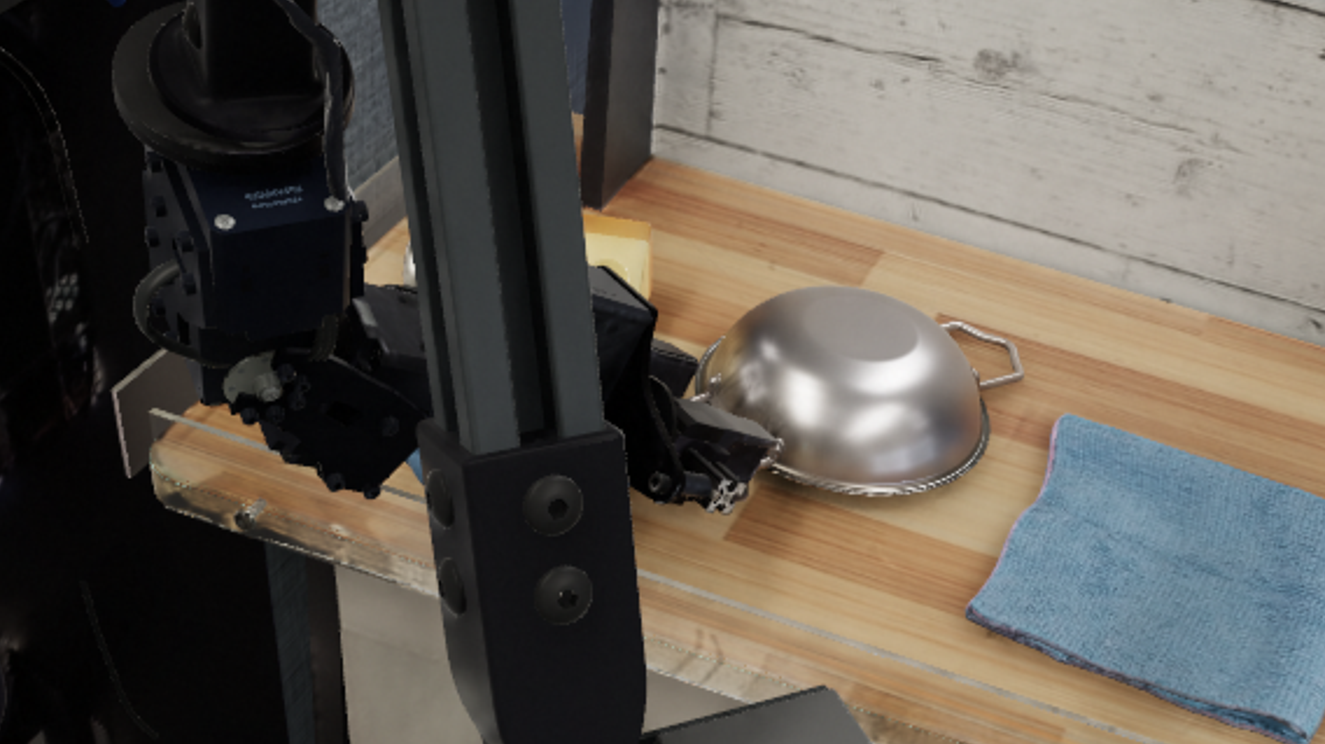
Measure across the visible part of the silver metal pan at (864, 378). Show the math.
True size ≈ 9.4 cm
Edge pixels: (709, 345), (988, 438)
Size in pixels = √((988 − 709)² + (438 − 345)²) = 294 px
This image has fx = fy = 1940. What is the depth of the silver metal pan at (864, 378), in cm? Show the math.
Depth = focal length × true size / size in pixels = 1940 × 9.4 / 294 = 62.0 cm
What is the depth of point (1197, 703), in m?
0.54
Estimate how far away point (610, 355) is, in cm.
52.1
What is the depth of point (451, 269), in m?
0.26
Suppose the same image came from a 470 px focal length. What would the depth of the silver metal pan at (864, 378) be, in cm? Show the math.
Depth = focal length × true size / size in pixels = 470 × 9.4 / 294 = 15.0 cm
